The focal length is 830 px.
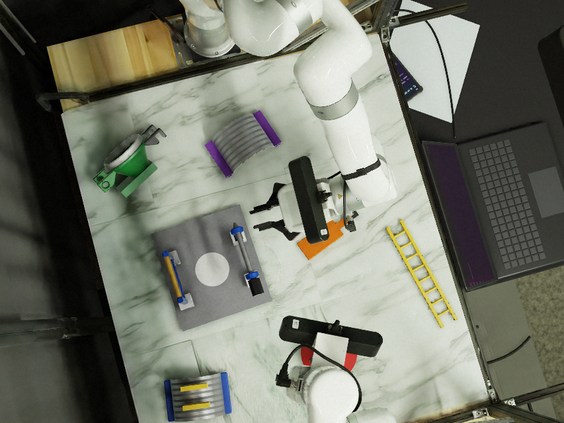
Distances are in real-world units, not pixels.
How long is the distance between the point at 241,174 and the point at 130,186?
0.252m

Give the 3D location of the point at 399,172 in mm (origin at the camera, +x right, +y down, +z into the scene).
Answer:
(272, -91, 1929)

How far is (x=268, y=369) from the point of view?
185.9 centimetres

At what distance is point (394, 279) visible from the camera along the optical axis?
1.895 metres

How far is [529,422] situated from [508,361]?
1122 mm

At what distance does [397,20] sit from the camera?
1955 mm

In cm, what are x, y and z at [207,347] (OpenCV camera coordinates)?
(-16.5, 30.3, 186.2)

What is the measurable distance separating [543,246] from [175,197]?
939 mm

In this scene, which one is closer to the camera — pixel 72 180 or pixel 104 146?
pixel 104 146

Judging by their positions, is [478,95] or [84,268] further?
[84,268]

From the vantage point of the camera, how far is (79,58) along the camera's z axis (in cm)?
194.5

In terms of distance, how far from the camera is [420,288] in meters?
1.885

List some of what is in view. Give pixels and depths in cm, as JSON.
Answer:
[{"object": "ladder", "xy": [444, 299], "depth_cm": 188.4}, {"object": "ribbed curved panel", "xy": [248, 141], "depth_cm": 185.8}, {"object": "hopper", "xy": [129, 162], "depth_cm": 181.7}, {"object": "curved wall panel", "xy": [196, 390], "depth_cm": 179.3}, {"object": "laptop", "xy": [483, 183], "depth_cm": 212.4}]

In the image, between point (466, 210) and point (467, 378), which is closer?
point (467, 378)

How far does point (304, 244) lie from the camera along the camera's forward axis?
1.893 metres

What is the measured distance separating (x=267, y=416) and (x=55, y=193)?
0.951m

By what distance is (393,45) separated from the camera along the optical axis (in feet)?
7.161

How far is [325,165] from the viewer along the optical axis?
1926 mm
